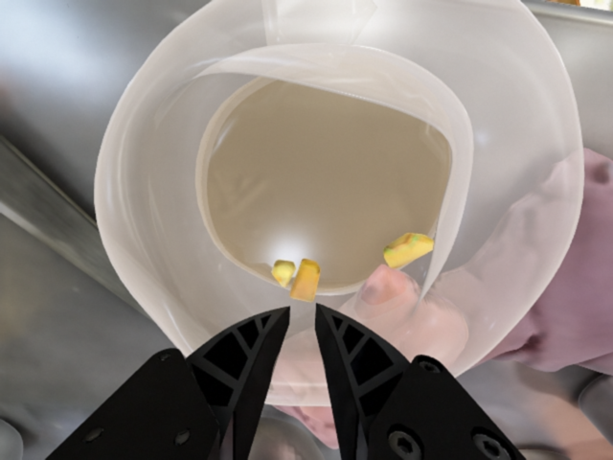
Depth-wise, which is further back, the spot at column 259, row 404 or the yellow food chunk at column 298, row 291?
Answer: The yellow food chunk at column 298, row 291.
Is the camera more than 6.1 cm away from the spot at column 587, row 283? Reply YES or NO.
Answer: YES.
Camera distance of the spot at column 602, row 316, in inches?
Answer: 3.5 in.
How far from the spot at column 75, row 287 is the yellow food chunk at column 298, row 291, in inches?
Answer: 6.7 in.
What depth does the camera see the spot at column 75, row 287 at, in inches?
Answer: 6.2 in.
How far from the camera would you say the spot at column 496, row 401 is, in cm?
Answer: 20.6 cm.
